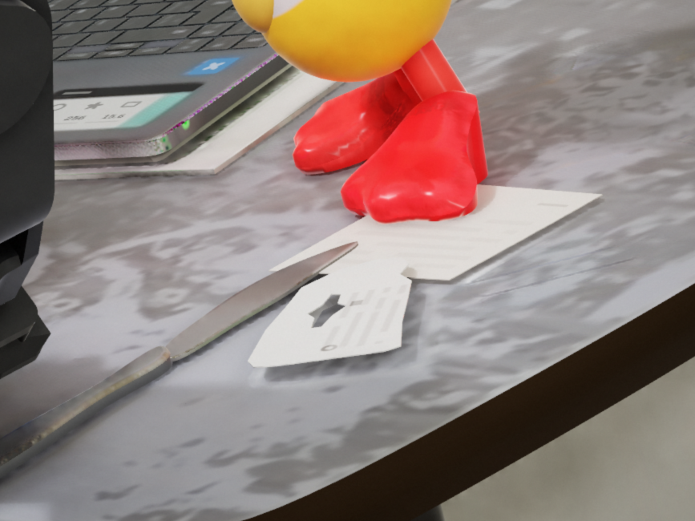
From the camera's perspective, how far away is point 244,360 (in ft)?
3.571

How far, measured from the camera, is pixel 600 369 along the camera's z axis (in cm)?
102.8

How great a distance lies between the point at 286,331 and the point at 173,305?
0.083 m

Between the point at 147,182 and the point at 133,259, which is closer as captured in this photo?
the point at 133,259

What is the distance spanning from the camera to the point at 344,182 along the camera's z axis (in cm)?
123.7

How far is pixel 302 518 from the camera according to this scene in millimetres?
970

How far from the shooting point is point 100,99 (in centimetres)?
136.9

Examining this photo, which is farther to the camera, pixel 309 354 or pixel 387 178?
pixel 387 178

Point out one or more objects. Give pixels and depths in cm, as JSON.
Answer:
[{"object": "white packaging card", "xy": [369, 284], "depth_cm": 110.6}, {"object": "yellow duck toy", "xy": [417, 156], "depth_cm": 117.5}, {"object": "metal knife", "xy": [20, 449], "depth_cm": 104.8}]

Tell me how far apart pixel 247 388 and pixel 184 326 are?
7.5cm

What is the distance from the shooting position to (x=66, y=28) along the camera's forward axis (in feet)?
4.899

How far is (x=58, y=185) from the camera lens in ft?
4.336

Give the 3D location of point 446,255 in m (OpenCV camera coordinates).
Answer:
(0.034, -0.002, 1.128)

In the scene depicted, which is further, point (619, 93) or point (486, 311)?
point (619, 93)

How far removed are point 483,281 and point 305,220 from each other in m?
0.124

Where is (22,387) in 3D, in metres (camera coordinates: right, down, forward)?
(-0.112, 0.044, 1.115)

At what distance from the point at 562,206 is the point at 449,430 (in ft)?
0.561

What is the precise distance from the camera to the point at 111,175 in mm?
1312
